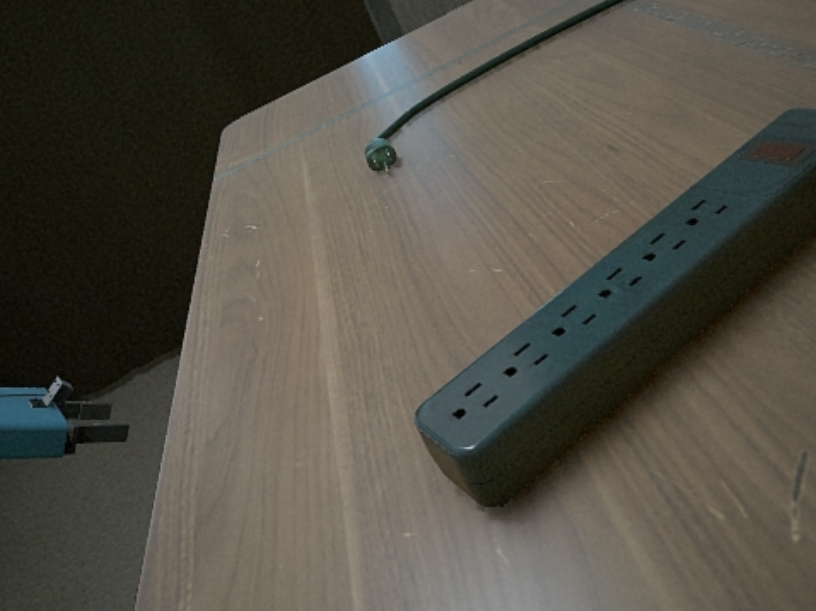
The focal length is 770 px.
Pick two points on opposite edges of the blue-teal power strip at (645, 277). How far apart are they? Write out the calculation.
Physical span ≈ 5.5 cm
Endpoints: (616, 245), (696, 335)
Span in pixels = √((696 − 616)² + (335 − 245)²) = 120 px
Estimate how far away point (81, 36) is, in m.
2.06
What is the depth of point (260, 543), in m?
0.35
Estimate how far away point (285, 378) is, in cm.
46.1
